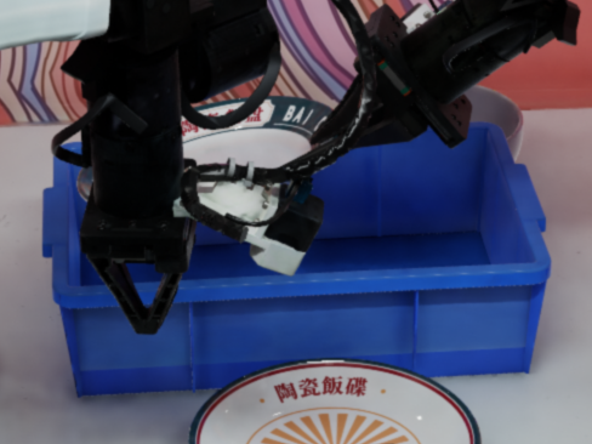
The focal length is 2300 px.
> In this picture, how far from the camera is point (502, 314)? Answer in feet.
5.5 feet.
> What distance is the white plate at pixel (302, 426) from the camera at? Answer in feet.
5.3 feet.
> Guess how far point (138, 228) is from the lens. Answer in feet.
4.6 feet.
